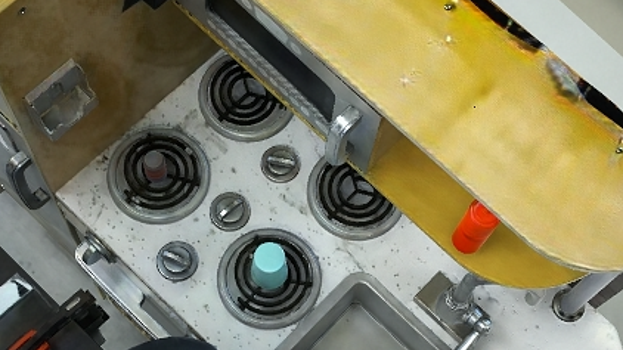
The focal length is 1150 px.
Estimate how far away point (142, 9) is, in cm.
130.8
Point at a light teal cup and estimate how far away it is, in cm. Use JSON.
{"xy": [264, 269], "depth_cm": 140.4}
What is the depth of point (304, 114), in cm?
129.4
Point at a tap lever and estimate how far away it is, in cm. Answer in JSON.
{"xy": [471, 340], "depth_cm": 145.0}
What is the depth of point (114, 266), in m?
1.602
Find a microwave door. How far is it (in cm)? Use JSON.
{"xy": [288, 59], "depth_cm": 123.7}
